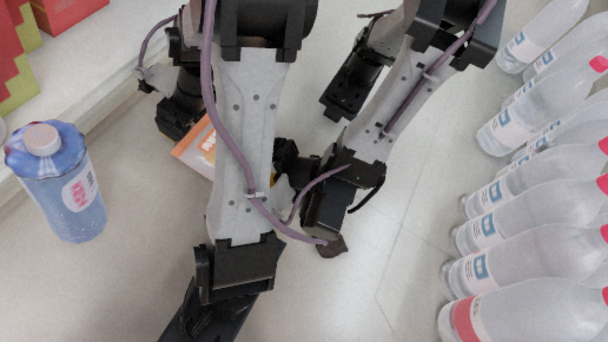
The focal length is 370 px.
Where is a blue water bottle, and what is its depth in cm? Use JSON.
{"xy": [78, 208], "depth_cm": 48.7}
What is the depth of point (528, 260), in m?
0.580
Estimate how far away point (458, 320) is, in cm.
63.7
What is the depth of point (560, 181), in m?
0.621
